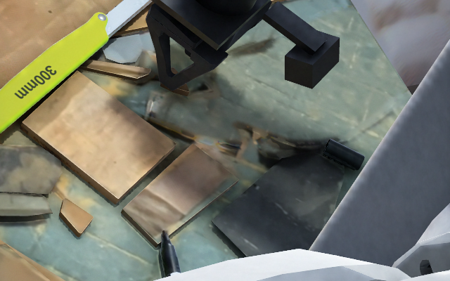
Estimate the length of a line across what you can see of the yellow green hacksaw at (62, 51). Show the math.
Physical size ≈ 2.6 cm
Edges: (55, 43), (76, 68)
Apparent size = sqrt((76 - 55)^2 + (68 - 43)^2) = 33 px
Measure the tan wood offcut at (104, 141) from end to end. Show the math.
Physical size ≈ 9.8 cm
Edges: (49, 97), (146, 175)
Apparent size = sqrt((146 - 49)^2 + (175 - 97)^2) = 124 px
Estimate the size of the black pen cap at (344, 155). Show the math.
Physical size ≈ 3.4 cm
Edges: (325, 146), (361, 164)
Apparent size = sqrt((361 - 325)^2 + (164 - 146)^2) = 40 px
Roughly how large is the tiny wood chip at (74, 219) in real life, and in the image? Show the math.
Physical size ≈ 2.4 cm
Edges: (60, 210), (87, 227)
Apparent size = sqrt((87 - 60)^2 + (227 - 210)^2) = 32 px
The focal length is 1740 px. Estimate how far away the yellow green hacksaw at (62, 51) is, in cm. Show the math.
Distance from the camera = focal length * physical size / apparent size = 1740 * 2.6 / 33 = 137.1 cm
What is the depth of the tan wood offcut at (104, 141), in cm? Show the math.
Distance from the camera = focal length * physical size / apparent size = 1740 * 9.8 / 124 = 137.5 cm
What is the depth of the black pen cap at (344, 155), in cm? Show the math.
Distance from the camera = focal length * physical size / apparent size = 1740 * 3.4 / 40 = 147.9 cm
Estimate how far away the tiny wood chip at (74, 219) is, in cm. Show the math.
Distance from the camera = focal length * physical size / apparent size = 1740 * 2.4 / 32 = 130.5 cm
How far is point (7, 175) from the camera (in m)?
1.294
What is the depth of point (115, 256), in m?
1.290
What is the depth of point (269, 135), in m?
1.419
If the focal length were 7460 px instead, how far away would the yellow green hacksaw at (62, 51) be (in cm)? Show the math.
Distance from the camera = focal length * physical size / apparent size = 7460 * 2.6 / 33 = 587.8 cm
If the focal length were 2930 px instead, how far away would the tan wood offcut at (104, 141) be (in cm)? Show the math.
Distance from the camera = focal length * physical size / apparent size = 2930 * 9.8 / 124 = 231.6 cm
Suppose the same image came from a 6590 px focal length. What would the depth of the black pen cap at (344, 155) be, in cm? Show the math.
Distance from the camera = focal length * physical size / apparent size = 6590 * 3.4 / 40 = 560.1 cm
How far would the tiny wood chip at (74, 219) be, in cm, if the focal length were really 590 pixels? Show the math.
Distance from the camera = focal length * physical size / apparent size = 590 * 2.4 / 32 = 44.2 cm
